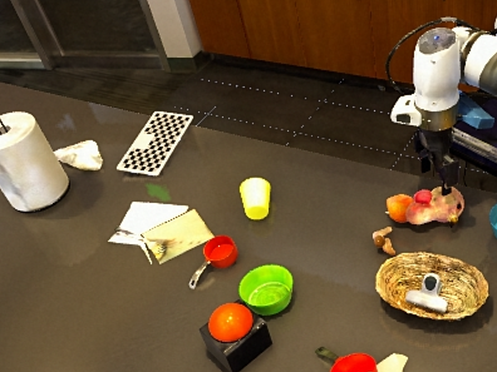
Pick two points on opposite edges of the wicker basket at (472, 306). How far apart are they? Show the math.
Actual size ~ 22.5 cm
Edges: (376, 275), (486, 297)
Size in pixels = sqrt((486 - 376)**2 + (297 - 275)**2) = 112 px
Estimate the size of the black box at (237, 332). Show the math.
Actual size ~ 12.4 cm
Edges: (214, 356), (256, 314)
Size in pixels = sqrt((256 - 214)**2 + (356 - 314)**2) = 59 px
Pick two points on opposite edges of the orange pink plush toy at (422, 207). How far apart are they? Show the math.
Actual size ~ 17.2 cm
Edges: (388, 207), (464, 207)
Size in pixels = 464 - 388 = 76 px
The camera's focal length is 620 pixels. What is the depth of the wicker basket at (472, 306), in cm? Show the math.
Depth = focal length * actual size / size in pixels = 620 * 22.5 / 112 = 124.6 cm
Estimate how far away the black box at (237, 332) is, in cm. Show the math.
Depth = focal length * actual size / size in pixels = 620 * 12.4 / 59 = 130.3 cm
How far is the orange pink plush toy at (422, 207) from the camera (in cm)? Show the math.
Depth = focal length * actual size / size in pixels = 620 * 17.2 / 76 = 140.3 cm
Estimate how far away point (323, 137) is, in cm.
329.3
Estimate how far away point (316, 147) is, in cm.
324.2
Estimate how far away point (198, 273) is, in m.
1.432
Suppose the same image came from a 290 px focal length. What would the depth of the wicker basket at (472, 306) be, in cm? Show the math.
Depth = focal length * actual size / size in pixels = 290 * 22.5 / 112 = 58.3 cm
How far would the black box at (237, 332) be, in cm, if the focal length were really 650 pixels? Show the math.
Depth = focal length * actual size / size in pixels = 650 * 12.4 / 59 = 136.6 cm
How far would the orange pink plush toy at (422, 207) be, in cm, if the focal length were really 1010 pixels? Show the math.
Depth = focal length * actual size / size in pixels = 1010 * 17.2 / 76 = 228.6 cm
